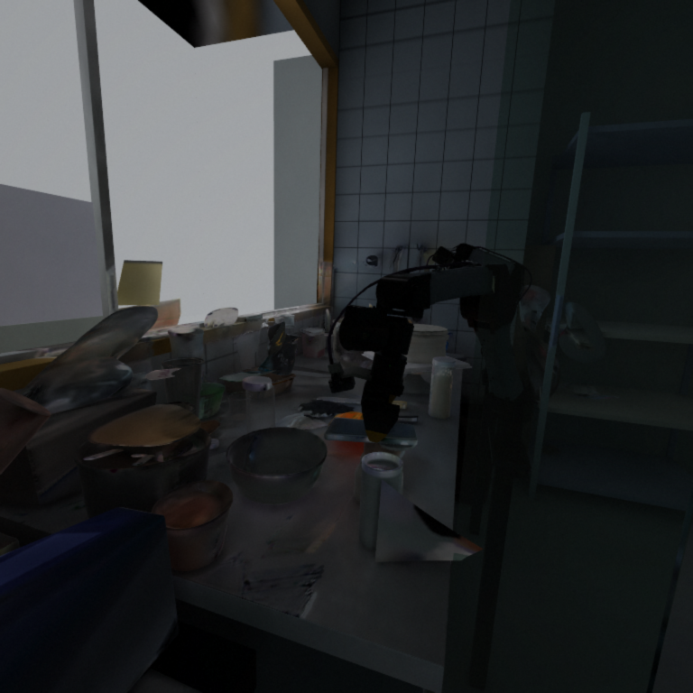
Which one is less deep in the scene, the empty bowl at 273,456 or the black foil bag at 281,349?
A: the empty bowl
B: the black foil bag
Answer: A
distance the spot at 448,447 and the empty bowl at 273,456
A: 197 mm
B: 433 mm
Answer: B
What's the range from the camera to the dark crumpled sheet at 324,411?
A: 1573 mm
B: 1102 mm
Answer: B
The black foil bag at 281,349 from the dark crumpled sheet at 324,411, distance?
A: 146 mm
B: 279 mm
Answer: B
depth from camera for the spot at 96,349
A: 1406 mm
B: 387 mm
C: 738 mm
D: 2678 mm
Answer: C
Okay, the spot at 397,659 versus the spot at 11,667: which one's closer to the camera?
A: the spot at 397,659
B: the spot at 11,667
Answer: B
